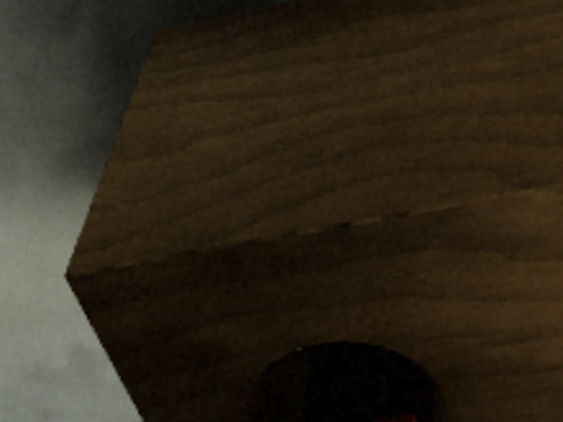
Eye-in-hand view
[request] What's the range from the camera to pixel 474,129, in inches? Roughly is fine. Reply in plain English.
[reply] Pixel 474,129 has a depth from the camera of 4 in.
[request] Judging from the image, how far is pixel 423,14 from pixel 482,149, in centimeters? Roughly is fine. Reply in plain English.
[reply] The distance from pixel 423,14 to pixel 482,149 is 3 cm.
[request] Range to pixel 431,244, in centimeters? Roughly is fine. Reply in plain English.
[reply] The z-distance from the camera to pixel 431,244 is 10 cm.
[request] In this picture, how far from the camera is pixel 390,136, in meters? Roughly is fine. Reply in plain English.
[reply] Along the camera's viewing axis, pixel 390,136 is 0.10 m out.
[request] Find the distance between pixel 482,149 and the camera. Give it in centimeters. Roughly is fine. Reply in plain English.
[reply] Relative to the camera, pixel 482,149 sits at a depth of 10 cm.
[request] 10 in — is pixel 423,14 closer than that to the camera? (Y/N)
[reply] Y.
